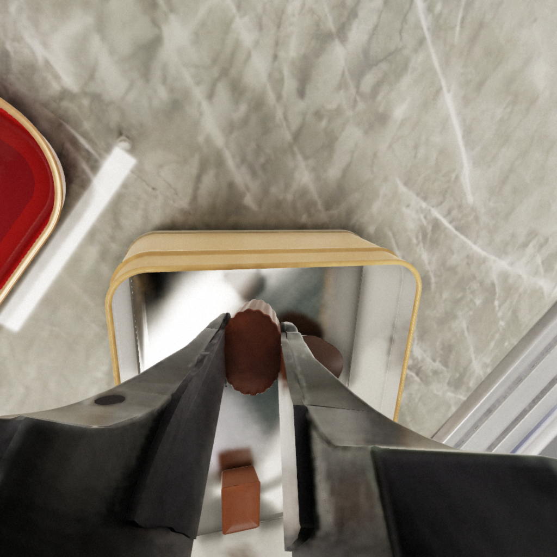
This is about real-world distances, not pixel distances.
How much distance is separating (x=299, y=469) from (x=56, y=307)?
0.138m

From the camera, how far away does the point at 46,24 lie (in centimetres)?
12.4

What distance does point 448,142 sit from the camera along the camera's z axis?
176 millimetres

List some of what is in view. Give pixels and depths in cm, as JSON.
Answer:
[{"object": "brown oblong chocolate", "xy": [257, 328], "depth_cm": 12.9}, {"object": "brown rectangular chocolate", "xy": [248, 509], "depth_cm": 20.2}]

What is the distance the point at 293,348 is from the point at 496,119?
16.3cm

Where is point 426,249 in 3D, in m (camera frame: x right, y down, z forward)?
(0.082, -0.016, 0.193)

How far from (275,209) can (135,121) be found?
2.69 inches

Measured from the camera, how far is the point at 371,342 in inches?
7.06

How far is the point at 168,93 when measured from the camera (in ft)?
0.458

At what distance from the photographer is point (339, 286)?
0.601ft

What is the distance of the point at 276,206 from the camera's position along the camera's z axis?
0.541ft

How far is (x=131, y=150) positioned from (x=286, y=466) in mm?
130

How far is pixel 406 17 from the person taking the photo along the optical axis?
0.152 metres

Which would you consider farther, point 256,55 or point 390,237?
point 390,237

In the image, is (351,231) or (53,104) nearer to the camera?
(53,104)

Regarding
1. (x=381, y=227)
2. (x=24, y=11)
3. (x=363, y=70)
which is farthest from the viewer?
(x=381, y=227)

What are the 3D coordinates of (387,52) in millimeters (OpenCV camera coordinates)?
(48, -100, 155)

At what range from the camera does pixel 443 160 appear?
17.8 centimetres
